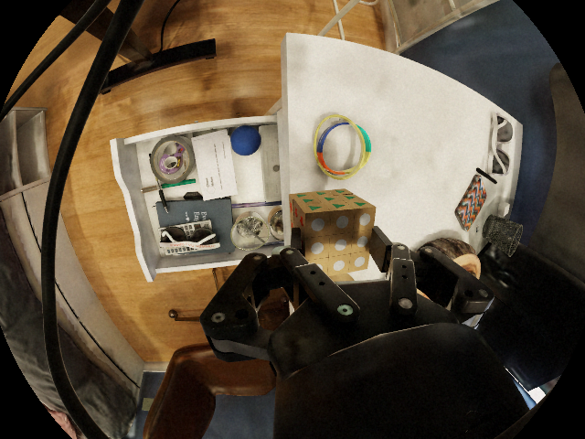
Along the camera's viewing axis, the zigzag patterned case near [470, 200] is 326mm out.
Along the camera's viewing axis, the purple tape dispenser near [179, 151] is 381mm out.
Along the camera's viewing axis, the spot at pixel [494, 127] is 285mm out.
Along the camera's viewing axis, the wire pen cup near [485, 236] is 398mm out.
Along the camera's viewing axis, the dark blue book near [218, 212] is 456mm out.
